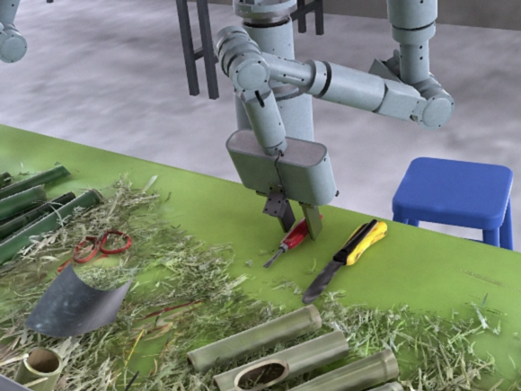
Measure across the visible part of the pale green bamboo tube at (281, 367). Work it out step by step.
Real size ≈ 3.5 cm
Opposite edges: (275, 352), (286, 380)
Apparent size = √((286 − 275)² + (380 − 352)²) = 30 px
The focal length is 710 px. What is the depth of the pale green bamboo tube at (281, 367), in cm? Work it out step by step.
Distance from the camera = focal length × real size / apparent size = 710 × 3.5 / 30 = 82.8 cm
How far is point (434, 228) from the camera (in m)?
2.527
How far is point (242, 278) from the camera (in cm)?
105.1
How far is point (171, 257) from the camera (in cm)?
111.2
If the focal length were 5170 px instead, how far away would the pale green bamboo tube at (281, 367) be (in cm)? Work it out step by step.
Distance from the camera = focal length × real size / apparent size = 5170 × 3.5 / 30 = 603.2 cm
